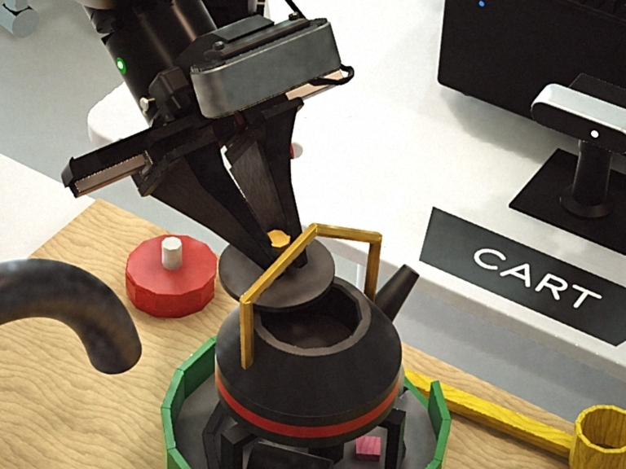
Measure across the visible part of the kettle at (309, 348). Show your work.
True span ≈ 11.9 cm
Edge pixels: (292, 446), (332, 225)
Span in pixels = √((332 - 292)² + (446 - 225)²) = 225 px
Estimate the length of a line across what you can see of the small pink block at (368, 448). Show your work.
True span ≈ 1.4 cm
Edge pixels: (355, 447), (380, 449)
Span in pixels = √((380 - 355)² + (449 - 447)²) = 25 px
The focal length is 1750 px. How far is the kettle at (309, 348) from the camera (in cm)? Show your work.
Distance from the camera = focal length × true span / span in pixels = 1750 × 11.9 / 225 = 92.6 cm
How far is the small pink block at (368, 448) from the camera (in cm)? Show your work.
Distance from the camera = focal length × true span / span in pixels = 1750 × 1.4 / 25 = 98.0 cm
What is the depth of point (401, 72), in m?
1.47
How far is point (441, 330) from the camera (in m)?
1.51
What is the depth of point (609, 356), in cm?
122.4
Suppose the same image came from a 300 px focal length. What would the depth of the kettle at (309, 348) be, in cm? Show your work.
Distance from the camera = focal length × true span / span in pixels = 300 × 11.9 / 225 = 15.9 cm
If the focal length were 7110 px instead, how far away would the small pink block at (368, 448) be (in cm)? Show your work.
Distance from the camera = focal length × true span / span in pixels = 7110 × 1.4 / 25 = 398.2 cm
